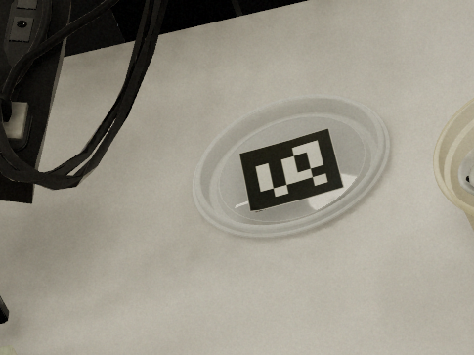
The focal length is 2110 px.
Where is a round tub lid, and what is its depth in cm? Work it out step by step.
Position in the image: (304, 151)
Edge pixels: (194, 204), (386, 127)
Apparent size = √((386 - 194)² + (204 - 127)²) = 207 px
Real size ≈ 12.1 cm
Depth = focal length · real size / apparent size = 2110 · 12.1 / 207 = 123.3 cm
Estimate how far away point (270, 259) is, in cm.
119.4
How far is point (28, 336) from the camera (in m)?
1.206
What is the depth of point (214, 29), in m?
1.370
